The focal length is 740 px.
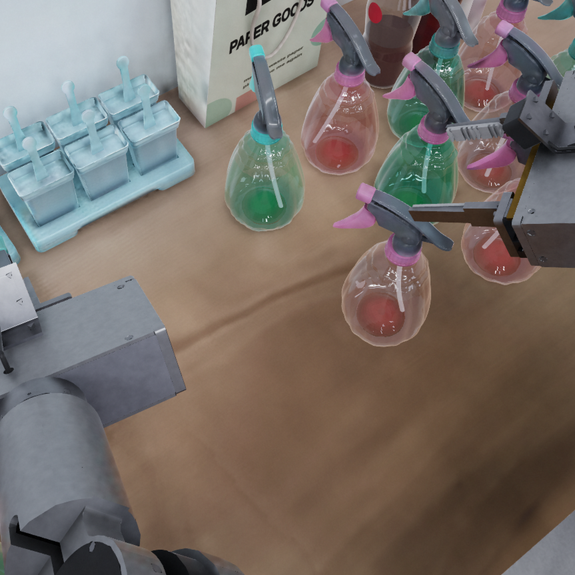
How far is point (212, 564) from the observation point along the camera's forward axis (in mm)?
278

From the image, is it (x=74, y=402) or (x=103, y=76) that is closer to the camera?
(x=74, y=402)

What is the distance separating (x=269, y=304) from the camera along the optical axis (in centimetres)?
77.6

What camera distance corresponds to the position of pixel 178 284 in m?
0.782

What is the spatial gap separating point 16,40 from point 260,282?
0.347 m

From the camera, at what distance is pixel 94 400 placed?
38.4 centimetres

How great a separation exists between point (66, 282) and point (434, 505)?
1.401 ft

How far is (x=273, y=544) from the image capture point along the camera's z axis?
66.6 cm

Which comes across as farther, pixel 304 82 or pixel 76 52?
pixel 304 82

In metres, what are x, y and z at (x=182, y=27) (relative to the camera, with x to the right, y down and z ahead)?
(-0.114, -0.284, 0.788)

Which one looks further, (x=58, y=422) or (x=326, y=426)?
(x=326, y=426)

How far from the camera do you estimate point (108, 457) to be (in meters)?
0.325

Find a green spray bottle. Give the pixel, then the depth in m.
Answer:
[264,169], 0.730 m

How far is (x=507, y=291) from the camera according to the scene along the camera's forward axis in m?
0.797

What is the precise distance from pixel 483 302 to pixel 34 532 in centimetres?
59.5

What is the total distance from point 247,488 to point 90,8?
0.501m

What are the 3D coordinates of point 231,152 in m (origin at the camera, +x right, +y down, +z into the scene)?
(-0.066, -0.160, 0.867)

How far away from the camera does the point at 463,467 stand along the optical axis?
2.318ft
